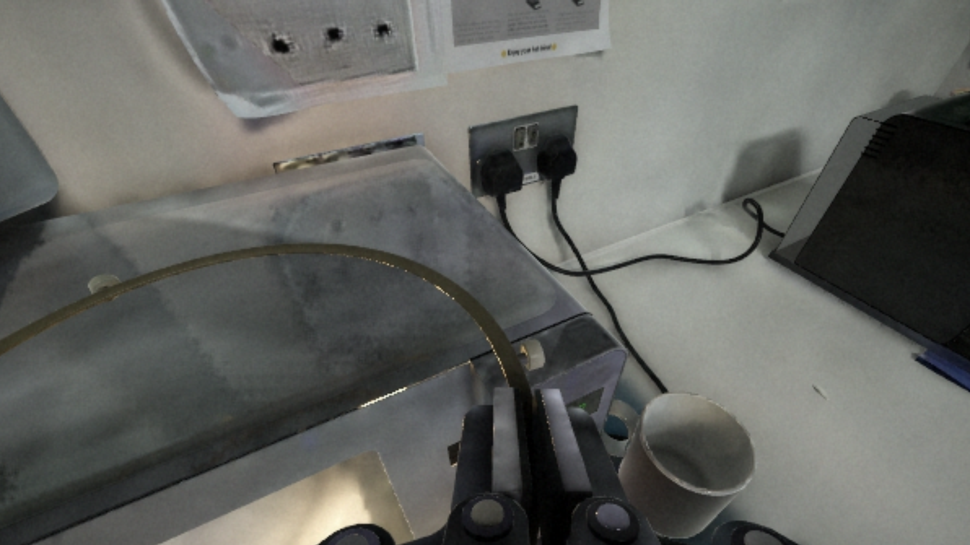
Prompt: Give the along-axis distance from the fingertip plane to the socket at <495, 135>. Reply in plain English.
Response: It's 391 mm.

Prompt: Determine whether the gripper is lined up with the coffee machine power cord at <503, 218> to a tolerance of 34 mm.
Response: Yes.

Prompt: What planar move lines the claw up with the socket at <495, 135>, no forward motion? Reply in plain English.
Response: Correction is 6 mm left and 111 mm up.

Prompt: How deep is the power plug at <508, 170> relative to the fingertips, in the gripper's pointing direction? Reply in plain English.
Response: Around 387 mm forward.

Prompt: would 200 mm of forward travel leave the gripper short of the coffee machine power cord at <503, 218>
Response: Yes.

